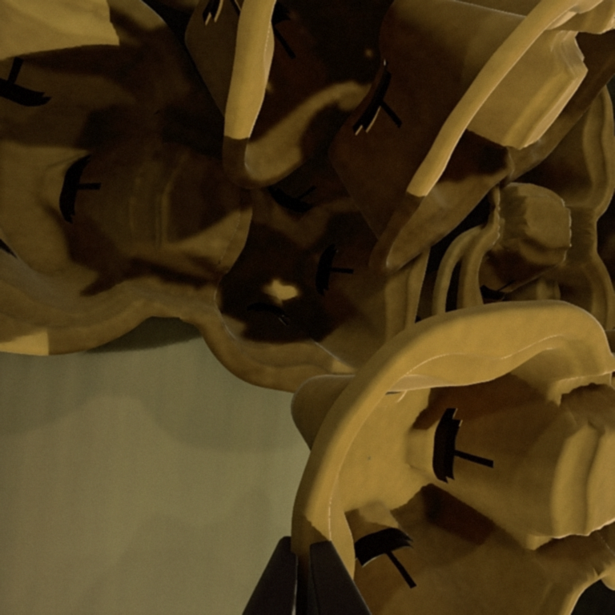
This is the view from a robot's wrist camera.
Of the point at (362, 587) and the point at (549, 86), which has the smaller depth?
The point at (362, 587) is closest.

Could you estimate how much farther the point at (41, 14) is from the camera than the point at (264, 41)?
Around 33 millimetres, I think.

depth from camera for the point at (545, 162)
The camera is 313 millimetres from the point at (545, 162).

Looking at this photo, what's the depth of the point at (336, 178)?
I'd estimate 220 millimetres.

depth from camera for the point at (393, 80)
Maybe 165 millimetres.

Measure the point at (264, 41) to the point at (336, 178), straight line.
About 108 millimetres, straight-line.

